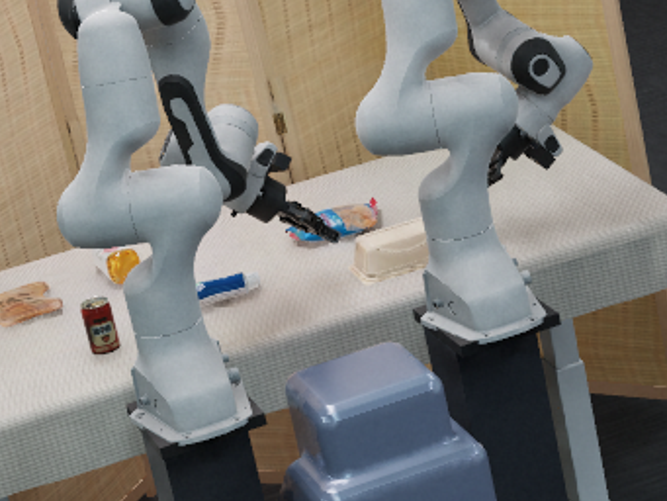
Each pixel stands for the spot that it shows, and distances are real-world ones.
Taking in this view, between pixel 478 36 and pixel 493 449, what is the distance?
0.742m

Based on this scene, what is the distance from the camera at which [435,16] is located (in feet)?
11.405

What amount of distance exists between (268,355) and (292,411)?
0.228 m

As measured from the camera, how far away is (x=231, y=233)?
4.260 m

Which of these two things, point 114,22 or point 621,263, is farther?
point 621,263

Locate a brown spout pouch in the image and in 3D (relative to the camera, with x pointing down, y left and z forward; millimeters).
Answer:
(28,304), at (99, 560, 4094)

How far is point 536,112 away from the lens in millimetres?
3892

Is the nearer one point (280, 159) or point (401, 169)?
point (280, 159)

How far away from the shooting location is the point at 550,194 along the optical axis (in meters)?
4.103

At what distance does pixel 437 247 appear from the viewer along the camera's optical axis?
11.715 ft

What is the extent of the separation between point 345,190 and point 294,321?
63.2 centimetres

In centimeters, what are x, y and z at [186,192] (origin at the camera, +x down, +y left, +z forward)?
(-8.6, 21.9, 334.1)

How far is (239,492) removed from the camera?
11.527ft

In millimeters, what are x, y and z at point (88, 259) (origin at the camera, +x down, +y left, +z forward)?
(17, 470, 4291)

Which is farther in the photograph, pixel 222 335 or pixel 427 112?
pixel 222 335

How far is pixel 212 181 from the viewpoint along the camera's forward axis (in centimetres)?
336.7

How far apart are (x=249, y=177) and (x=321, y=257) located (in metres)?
0.304

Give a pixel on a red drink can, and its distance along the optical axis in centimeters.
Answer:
(94,327), 379.7 centimeters

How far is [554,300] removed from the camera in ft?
12.697
